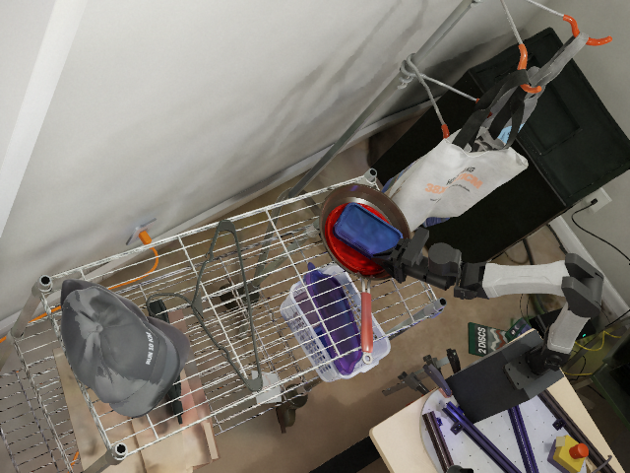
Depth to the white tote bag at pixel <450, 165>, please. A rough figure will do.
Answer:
7 feet
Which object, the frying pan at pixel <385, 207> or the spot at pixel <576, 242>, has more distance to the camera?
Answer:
the spot at pixel <576, 242>
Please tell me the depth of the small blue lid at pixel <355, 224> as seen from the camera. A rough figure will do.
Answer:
7 feet
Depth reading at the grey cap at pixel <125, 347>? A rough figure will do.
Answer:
6 feet
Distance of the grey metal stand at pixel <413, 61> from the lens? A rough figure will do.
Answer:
8 feet
